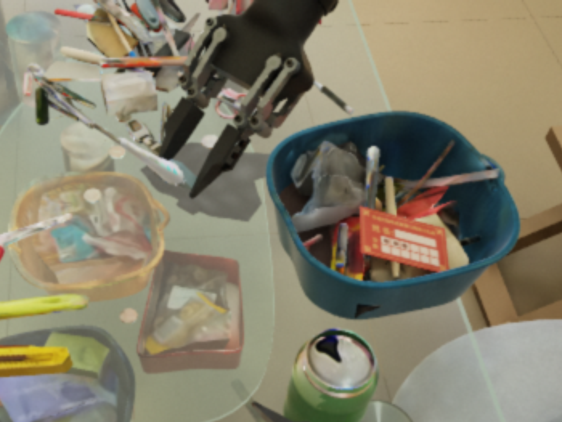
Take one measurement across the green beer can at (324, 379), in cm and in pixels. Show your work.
Physical span ≈ 6.4 cm
Endpoints: (292, 365), (369, 401)
Apparent span = sqrt((369 - 292)^2 + (401 - 365)^2) = 85 px
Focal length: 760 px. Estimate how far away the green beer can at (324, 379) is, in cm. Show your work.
Depth = focal length * physical span / apparent span = 760 * 6.4 / 85 = 57.2 cm
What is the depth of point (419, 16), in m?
1.739
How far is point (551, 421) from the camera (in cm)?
84.3
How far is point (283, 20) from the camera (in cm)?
53.5
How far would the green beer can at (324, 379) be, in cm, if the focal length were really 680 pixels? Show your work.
Depth = focal length * physical span / apparent span = 680 * 6.4 / 85 = 51.2 cm
